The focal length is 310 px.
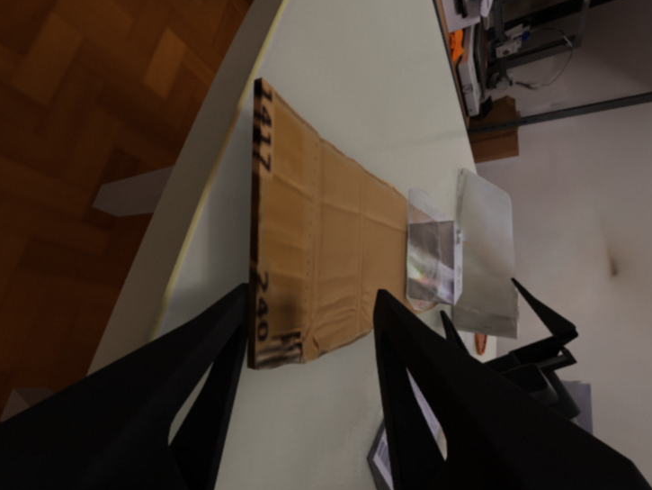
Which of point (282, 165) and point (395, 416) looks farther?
point (282, 165)

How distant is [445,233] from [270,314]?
203 mm

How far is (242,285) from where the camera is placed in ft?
0.35

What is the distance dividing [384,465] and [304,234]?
0.21m

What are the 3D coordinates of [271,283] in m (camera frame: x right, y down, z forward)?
(-0.021, 0.014, 0.114)

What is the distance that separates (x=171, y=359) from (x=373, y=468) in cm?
24.8

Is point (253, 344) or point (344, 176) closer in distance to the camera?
point (253, 344)

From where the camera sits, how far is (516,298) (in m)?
0.45

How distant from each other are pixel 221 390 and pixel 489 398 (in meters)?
0.07

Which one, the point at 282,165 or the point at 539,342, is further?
the point at 539,342

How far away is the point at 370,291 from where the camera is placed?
8.35 inches

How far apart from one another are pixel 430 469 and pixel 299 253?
0.277ft

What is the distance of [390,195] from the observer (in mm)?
247

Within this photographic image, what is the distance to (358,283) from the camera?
19.5 cm

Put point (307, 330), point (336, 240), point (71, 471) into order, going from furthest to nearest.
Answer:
point (336, 240) → point (307, 330) → point (71, 471)

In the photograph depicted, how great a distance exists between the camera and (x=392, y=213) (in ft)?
0.82

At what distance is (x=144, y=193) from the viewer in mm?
594

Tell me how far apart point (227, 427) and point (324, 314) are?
7.1 cm

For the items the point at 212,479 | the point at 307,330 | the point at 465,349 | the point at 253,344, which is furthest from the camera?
the point at 465,349

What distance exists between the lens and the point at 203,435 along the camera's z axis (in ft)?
0.28

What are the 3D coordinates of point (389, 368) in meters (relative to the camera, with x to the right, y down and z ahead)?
(0.020, 0.040, 0.099)

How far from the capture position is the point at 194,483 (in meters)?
0.08

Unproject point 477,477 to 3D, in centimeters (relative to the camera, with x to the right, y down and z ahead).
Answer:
(2.3, 3.6, 4.8)
